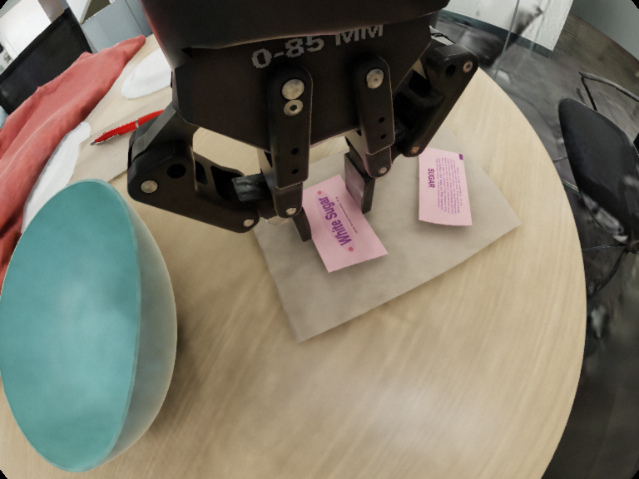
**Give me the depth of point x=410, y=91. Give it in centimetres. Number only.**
10.4

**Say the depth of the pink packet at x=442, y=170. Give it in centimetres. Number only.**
16.6

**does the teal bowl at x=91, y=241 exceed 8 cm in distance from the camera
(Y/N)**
Y

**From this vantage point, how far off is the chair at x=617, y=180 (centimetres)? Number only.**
43.9

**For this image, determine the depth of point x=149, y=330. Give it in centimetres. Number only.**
8.7

